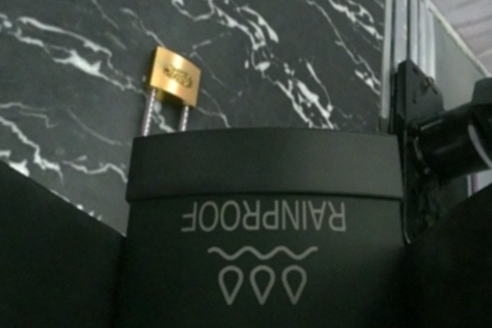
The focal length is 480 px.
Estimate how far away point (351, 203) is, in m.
0.095
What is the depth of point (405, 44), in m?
0.531
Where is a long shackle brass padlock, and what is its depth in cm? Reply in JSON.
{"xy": [171, 76], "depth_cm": 25.8}
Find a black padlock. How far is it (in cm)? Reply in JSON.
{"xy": [193, 257], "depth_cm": 9.0}
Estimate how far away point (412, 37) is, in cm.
54.9
